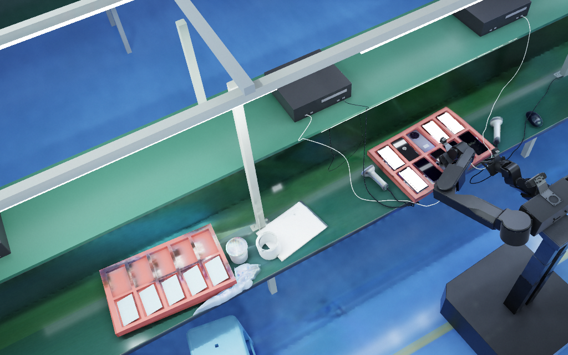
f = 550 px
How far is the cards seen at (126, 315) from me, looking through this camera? 2.52 m or so.
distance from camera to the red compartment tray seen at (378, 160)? 2.98 m from the camera.
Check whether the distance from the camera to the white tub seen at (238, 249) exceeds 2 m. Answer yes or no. Yes
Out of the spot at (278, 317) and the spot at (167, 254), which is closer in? The spot at (167, 254) sits closer.
